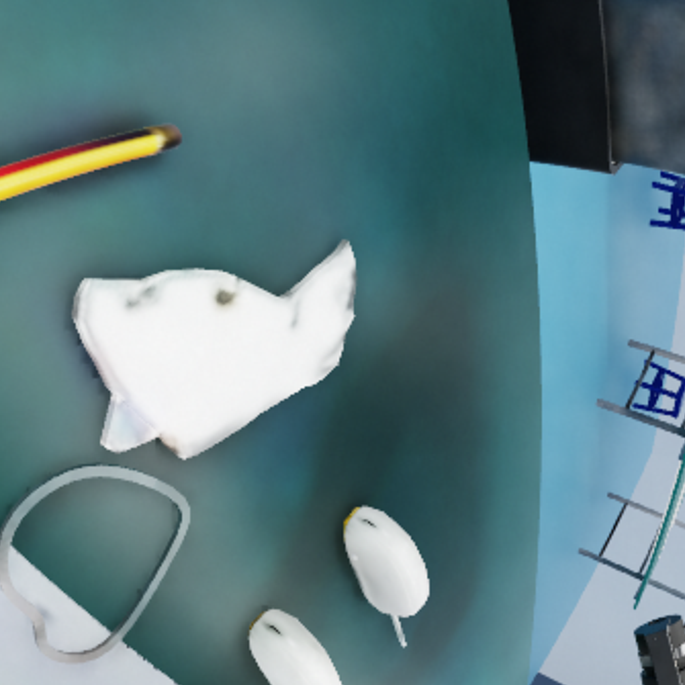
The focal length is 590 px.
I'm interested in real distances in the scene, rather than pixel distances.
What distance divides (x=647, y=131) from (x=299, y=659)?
422 mm

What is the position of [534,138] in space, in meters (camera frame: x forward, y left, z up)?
(0.446, -0.151, 0.170)

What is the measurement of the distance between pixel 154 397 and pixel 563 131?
378 millimetres

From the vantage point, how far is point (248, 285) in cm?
22.0

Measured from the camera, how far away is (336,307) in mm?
266

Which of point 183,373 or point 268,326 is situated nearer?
point 183,373

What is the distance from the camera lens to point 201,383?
0.688ft

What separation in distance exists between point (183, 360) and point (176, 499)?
0.056 metres

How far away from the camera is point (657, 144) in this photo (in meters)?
0.389

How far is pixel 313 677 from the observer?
0.842 ft

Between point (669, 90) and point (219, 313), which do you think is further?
point (669, 90)

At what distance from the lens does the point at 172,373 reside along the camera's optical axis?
20.0 cm

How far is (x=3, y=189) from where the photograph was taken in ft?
0.443

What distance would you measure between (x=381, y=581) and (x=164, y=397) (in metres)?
0.183

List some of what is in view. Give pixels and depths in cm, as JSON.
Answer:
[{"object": "crumpled white cloth", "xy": [230, 362], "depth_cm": 22.0}, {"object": "grey rubber band", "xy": [70, 473], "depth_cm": 17.6}]

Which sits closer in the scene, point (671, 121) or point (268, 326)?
point (268, 326)

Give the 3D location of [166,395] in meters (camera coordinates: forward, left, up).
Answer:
(0.200, 0.061, -0.017)

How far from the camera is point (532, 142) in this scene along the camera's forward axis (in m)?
0.450
